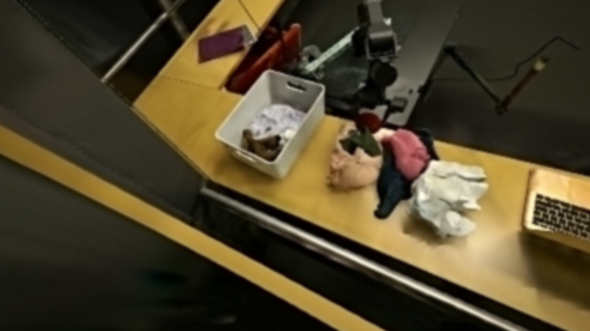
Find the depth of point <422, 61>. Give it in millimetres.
In camera coordinates, point <422, 61> has a depth of 1186 millimetres.
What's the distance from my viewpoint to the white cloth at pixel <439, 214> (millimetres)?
The white cloth at pixel <439, 214> lies at roughly 815 millimetres from the camera.
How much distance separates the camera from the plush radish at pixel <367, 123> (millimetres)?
The z-distance from the camera to the plush radish at pixel <367, 123> is 834 millimetres.
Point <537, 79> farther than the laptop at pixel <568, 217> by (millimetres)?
The extra depth of point <537, 79> over the laptop at pixel <568, 217> is 1102 millimetres.
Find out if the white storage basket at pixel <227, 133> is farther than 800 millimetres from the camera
Yep.
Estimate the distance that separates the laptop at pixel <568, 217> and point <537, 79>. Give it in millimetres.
Point <537, 79> lies at a distance from the laptop at pixel <568, 217> of about 1582 millimetres.
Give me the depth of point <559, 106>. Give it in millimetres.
Point <559, 106> has a depth from the camera of 1822 millimetres.
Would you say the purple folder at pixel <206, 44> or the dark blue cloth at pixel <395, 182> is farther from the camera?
Comparing the purple folder at pixel <206, 44> with the dark blue cloth at pixel <395, 182>, the object at greater depth is the purple folder.
